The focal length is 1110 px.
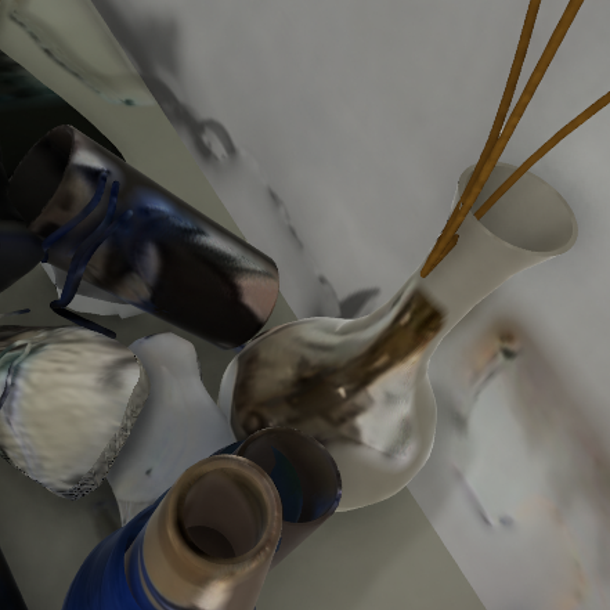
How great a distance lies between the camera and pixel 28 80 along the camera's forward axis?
1.943ft

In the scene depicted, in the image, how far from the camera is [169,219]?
502 millimetres

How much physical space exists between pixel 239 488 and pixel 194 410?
143 millimetres

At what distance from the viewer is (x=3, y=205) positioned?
467mm

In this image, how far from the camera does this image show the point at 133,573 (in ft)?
1.27

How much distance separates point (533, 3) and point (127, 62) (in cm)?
39.1

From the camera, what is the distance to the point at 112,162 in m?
0.49

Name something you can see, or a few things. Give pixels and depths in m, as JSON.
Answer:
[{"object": "cream yarn ball", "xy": [72, 407], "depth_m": 0.472}, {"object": "tall blue yarn cone", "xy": [174, 562], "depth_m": 0.351}]

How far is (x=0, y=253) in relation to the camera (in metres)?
0.45

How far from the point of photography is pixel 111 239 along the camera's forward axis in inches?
19.06

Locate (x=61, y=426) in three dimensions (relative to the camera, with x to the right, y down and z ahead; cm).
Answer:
(-10.0, 4.9, 47.1)

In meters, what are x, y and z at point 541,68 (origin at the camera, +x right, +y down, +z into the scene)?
(0.065, -0.065, 0.295)

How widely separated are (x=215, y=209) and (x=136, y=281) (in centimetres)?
13.6

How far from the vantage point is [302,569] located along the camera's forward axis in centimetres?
53.8
